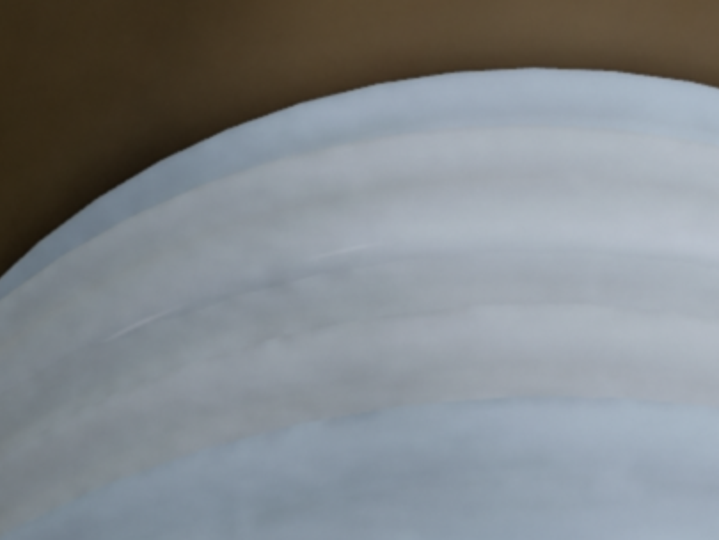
what depth is the spot at pixel x=18, y=404 at
[a] 15 cm [b] 8 cm
b
Give me the depth of the spot at pixel x=407, y=214.
[a] 4 cm [b] 8 cm
b
Determine whether the spot at pixel x=361, y=279 is positioned at a distance of less than 4 cm from the camera.
[a] No [b] Yes
a
Looking at this photo, what's the depth of the spot at pixel x=707, y=416?
[a] 32 cm [b] 3 cm [c] 15 cm [d] 7 cm
d
